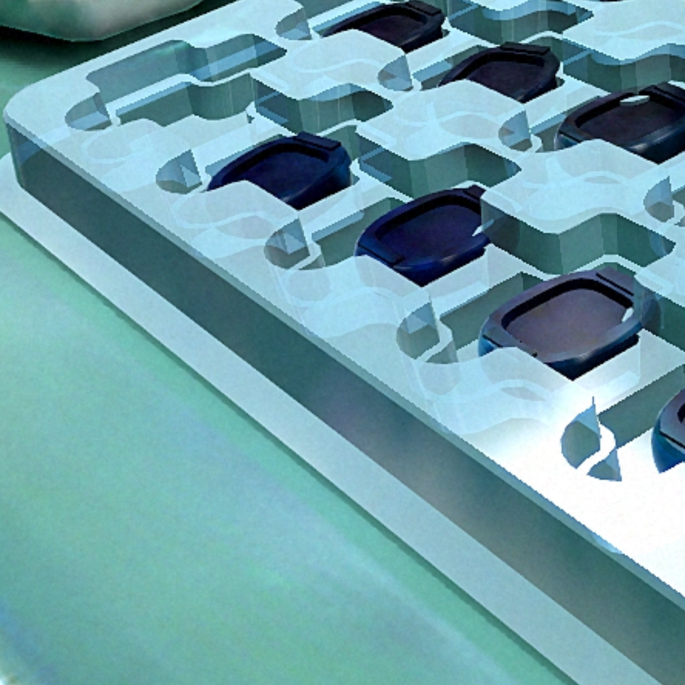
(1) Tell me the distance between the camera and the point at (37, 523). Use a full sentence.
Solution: From where the picture was taken, the point at (37, 523) is about 10.3 inches away.
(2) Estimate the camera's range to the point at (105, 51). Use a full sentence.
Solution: The camera sees the point at (105, 51) at a depth of 16.5 inches.
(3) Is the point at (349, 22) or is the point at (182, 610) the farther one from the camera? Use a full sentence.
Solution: In terms of distance to the camera, between the point at (349, 22) and the point at (182, 610) the larger belongs to the point at (349, 22).
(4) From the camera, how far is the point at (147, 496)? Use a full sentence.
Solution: The z-distance from the camera to the point at (147, 496) is 10.3 inches.
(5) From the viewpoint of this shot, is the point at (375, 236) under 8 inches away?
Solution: nope
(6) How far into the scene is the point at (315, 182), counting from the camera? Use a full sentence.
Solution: The range from the camera to the point at (315, 182) is 12.5 inches.
